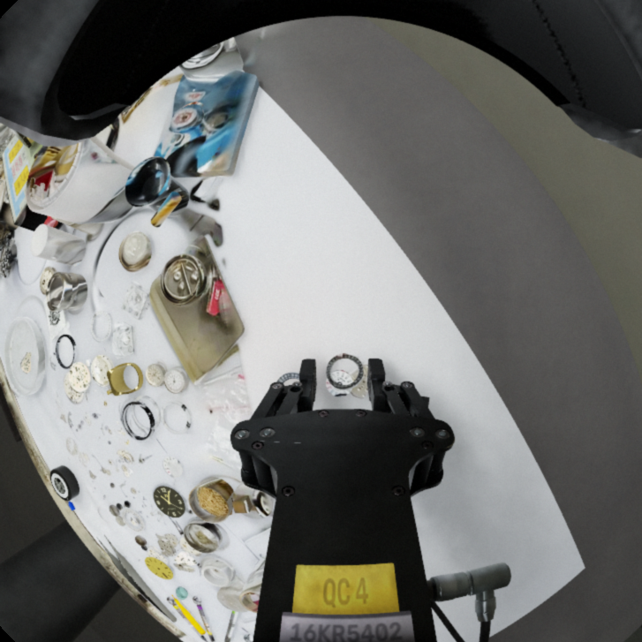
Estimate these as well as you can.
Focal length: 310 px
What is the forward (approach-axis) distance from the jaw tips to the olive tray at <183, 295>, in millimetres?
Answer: 27 mm
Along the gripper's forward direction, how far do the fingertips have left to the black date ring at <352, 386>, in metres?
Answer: 0.005 m
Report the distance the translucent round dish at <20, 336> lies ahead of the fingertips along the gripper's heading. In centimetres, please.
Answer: 2.2 cm
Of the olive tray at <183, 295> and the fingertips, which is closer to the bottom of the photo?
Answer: the fingertips
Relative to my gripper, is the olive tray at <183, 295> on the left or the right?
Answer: left
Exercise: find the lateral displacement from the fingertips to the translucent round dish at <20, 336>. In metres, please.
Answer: left by 0.321 m
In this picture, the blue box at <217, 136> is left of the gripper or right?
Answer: left
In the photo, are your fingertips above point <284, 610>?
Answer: yes
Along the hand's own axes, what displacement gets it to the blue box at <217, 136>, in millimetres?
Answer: left by 93 mm, then up by 152 mm, then forward by 77 mm
